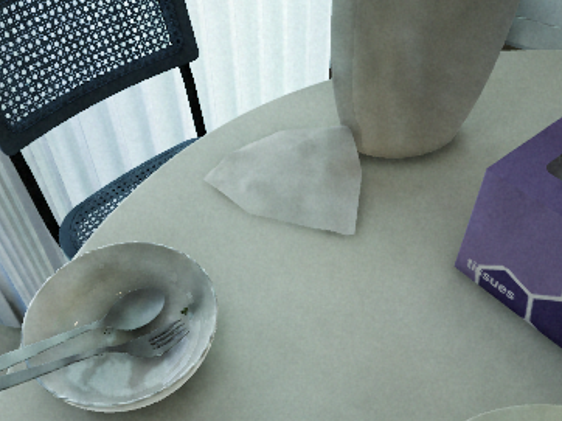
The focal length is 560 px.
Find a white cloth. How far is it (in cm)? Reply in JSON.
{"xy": [312, 177], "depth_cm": 64.1}
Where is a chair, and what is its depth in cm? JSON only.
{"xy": [3, 129], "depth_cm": 97.7}
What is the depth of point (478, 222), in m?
0.504
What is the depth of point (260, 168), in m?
0.667
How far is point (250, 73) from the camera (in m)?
1.754
